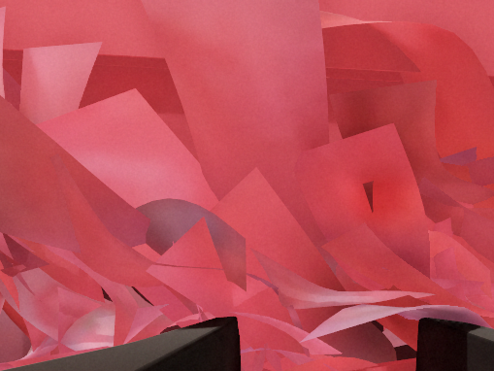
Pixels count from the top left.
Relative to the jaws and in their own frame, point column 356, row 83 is 0.005 metres right, 0.045 metres up and 0.007 metres forward.
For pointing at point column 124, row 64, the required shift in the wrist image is up.
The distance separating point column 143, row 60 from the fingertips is 0.058 metres.
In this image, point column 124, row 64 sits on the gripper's left.
